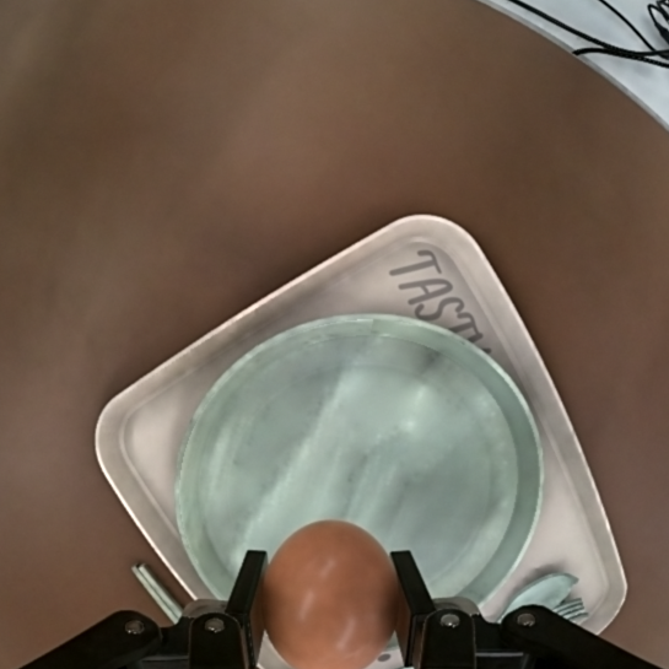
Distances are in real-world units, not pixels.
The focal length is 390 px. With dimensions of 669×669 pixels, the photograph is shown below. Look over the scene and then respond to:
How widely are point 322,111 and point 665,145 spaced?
0.277 m

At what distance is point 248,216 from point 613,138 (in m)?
0.259

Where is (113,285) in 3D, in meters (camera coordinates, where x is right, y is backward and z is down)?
(-0.122, -0.192, -0.028)

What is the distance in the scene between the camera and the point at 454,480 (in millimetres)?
187

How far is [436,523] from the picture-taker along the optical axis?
18.6cm

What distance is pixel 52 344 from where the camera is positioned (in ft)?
0.620

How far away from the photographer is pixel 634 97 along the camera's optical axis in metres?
0.217

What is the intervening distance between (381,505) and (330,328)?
94 mm

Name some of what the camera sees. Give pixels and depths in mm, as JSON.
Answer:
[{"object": "brown egg", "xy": [330, 607], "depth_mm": 84}]

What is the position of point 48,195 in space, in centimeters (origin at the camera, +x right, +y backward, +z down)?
(-18.1, -19.2, -8.9)

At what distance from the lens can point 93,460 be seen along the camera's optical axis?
0.188 metres

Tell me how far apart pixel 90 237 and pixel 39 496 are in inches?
6.56

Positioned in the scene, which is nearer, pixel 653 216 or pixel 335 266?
pixel 335 266

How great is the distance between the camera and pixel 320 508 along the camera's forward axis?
0.184 m

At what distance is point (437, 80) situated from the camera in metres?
0.204

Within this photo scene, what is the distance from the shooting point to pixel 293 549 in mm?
97
